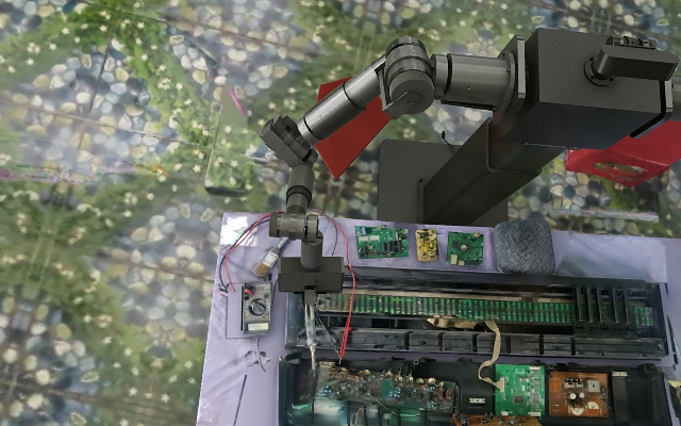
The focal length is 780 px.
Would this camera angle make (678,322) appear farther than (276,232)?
Yes

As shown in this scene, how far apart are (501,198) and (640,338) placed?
57.4cm

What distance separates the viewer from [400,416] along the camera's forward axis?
76.93 inches

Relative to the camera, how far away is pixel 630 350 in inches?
81.21

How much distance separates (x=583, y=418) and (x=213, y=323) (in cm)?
99.9

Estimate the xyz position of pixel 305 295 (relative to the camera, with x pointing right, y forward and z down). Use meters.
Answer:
(-0.080, 1.814, 0.192)

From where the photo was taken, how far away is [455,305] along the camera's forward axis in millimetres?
2031

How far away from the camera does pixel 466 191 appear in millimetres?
2320

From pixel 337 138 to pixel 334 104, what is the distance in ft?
2.316

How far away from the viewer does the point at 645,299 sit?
2.129 metres

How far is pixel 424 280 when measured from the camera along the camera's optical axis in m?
2.080

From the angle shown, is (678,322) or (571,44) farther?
(678,322)

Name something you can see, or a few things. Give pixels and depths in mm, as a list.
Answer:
- green circuit board [531, 402]: 2027 mm
- brown circuit board [572, 394]: 2010 mm
- gray cloth [521, 242]: 2120 mm

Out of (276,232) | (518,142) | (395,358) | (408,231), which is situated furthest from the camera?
(408,231)

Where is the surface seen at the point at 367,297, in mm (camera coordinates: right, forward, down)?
(70, 2001, 217)

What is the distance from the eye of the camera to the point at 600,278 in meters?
2.124

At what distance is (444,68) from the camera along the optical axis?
166.5cm

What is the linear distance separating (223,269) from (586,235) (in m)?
1.013
